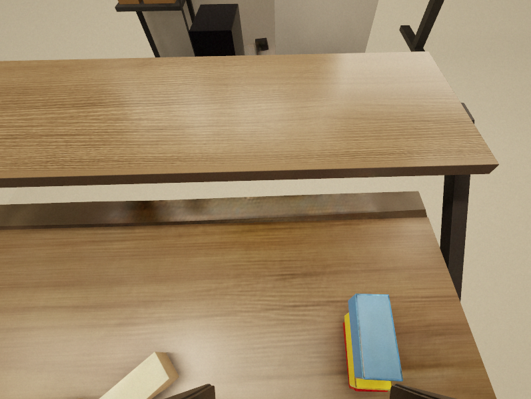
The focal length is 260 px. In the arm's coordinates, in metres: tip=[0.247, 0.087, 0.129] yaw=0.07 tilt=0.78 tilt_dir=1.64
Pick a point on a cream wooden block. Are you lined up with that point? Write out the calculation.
Cream wooden block: pixel (154, 379)
Going straight down, the gripper lands at: (290, 373)
Error right in the picture ≈ -0.128 m
Error up in the picture ≈ -0.004 m
Picture right, in the arm's axes = (cos(yaw), sin(yaw)) = (cos(0.07), sin(0.07)) = (0.998, 0.070)
Picture up, in the arm's axes = (-sin(yaw), cos(yaw)) = (-0.070, 0.998)
Move = error right × picture right + error up × picture up = -0.128 × (0.998, 0.070) + (-0.004) × (-0.070, 0.998) = (-0.127, -0.013) m
Target = tip + move = (0.247, 0.087) + (-0.127, -0.013) = (0.120, 0.074) m
Length of the move = √((-0.127)² + (-0.013)²) = 0.128 m
Lined up (within 0.02 m)? 0.128 ≥ 0.02, so no
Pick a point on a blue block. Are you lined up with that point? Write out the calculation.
Blue block: pixel (378, 321)
Going straight down, the gripper lands at: (290, 373)
Error right in the picture ≈ 0.072 m
Error up in the picture ≈ 0.037 m
Picture right, in the arm's axes = (cos(yaw), sin(yaw)) = (cos(0.07), sin(0.07)) = (0.998, 0.070)
Picture up, in the arm's axes = (-sin(yaw), cos(yaw)) = (-0.070, 0.998)
Move = error right × picture right + error up × picture up = 0.072 × (0.998, 0.070) + 0.037 × (-0.070, 0.998) = (0.069, 0.042) m
Target = tip + move = (0.247, 0.087) + (0.069, 0.042) = (0.316, 0.129) m
Length of the move = √(0.069² + 0.042²) = 0.081 m
Lined up (within 0.02 m)? 0.081 ≥ 0.02, so no
